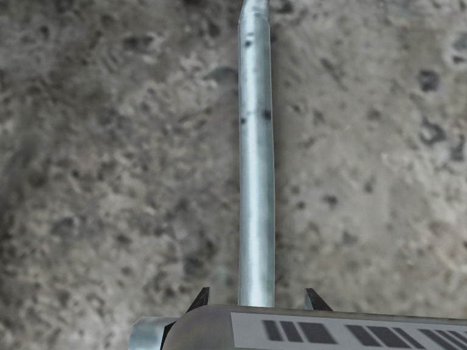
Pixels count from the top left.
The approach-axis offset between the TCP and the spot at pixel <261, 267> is 0.6 inches.
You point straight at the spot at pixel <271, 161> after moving 0.3 inches right and 1.5 inches up.
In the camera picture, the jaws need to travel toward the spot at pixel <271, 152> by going up.
